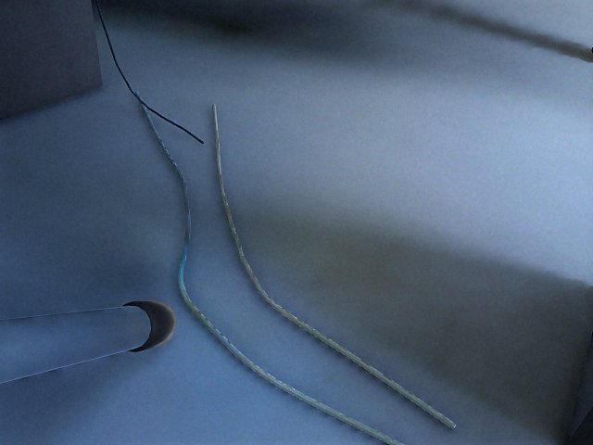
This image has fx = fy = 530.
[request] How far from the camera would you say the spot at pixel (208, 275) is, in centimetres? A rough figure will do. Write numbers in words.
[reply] thirty-three centimetres
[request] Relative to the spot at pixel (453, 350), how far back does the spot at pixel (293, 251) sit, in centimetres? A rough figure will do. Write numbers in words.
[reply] six centimetres
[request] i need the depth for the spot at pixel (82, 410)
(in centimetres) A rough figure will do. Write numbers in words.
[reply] twenty-four centimetres
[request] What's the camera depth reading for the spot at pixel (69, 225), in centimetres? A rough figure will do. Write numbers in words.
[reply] thirty-five centimetres
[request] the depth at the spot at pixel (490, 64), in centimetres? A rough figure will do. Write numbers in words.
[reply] seventy centimetres
